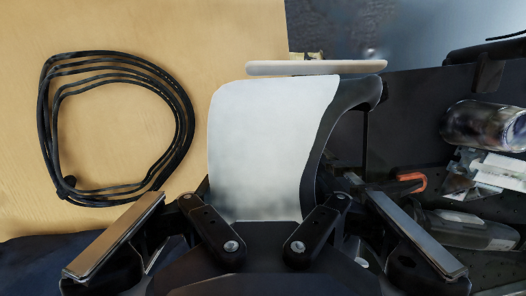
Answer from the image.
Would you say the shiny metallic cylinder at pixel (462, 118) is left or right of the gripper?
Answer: Should be right.
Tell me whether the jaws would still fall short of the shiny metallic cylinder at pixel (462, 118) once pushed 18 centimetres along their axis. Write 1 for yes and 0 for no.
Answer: 0
